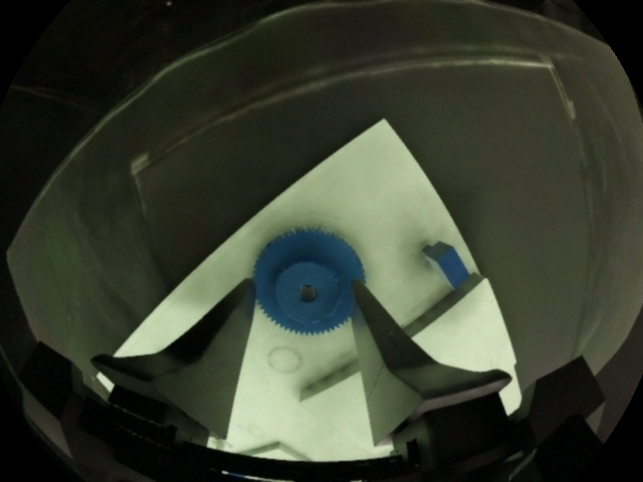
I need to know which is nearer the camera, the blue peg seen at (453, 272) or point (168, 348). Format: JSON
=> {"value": "point (168, 348)"}
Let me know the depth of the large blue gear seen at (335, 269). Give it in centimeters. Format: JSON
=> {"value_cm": 12.5}
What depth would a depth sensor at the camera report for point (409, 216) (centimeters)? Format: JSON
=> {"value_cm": 13.0}
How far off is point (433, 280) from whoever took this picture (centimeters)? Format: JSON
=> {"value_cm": 13.7}
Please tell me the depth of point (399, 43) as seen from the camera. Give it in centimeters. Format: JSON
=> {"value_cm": 11.5}
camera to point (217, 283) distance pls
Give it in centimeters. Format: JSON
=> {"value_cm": 13.7}
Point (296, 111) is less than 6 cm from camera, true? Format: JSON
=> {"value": false}
